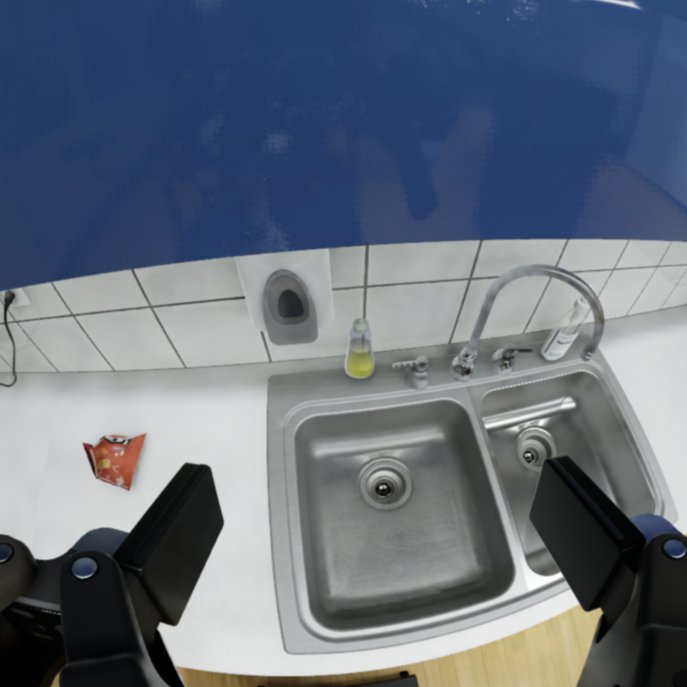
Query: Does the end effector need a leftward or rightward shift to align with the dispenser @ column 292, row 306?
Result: left
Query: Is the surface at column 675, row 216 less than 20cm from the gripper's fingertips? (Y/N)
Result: Y
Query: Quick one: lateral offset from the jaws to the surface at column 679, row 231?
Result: right 13.6cm
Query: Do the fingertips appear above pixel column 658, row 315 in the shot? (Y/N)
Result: N
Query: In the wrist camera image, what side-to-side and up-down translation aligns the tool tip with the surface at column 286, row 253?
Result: left 9.8cm and up 6.6cm
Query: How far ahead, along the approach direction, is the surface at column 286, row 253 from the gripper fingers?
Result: 35.0cm
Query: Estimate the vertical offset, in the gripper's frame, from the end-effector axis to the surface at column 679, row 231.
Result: up 7.7cm
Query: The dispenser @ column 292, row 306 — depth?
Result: 47.7cm
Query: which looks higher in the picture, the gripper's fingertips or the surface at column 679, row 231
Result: the surface at column 679, row 231
